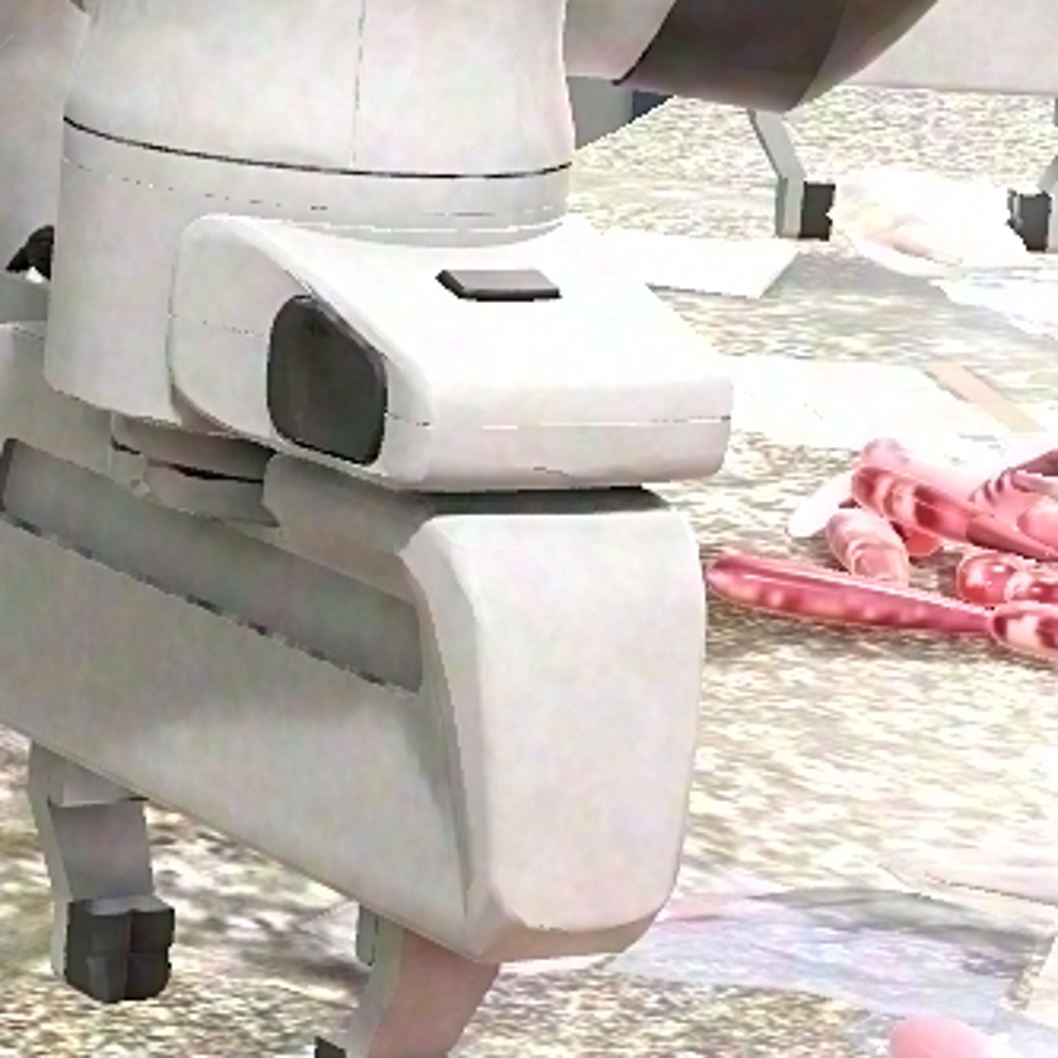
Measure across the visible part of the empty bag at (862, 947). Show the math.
Actual size ≈ 7.6 cm
Edge pixels: (667, 918), (1024, 972)
Apparent size = √((1024 - 667)² + (972 - 918)²) = 361 px
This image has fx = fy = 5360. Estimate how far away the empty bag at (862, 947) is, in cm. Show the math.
Distance = focal length · actual size / apparent size = 5360 · 7.6 / 361 = 112.8 cm
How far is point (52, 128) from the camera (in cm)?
176.2
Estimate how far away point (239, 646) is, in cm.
92.0
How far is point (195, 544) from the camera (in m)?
0.935
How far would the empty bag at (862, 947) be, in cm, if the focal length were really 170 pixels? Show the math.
Distance = focal length · actual size / apparent size = 170 · 7.6 / 361 = 3.6 cm
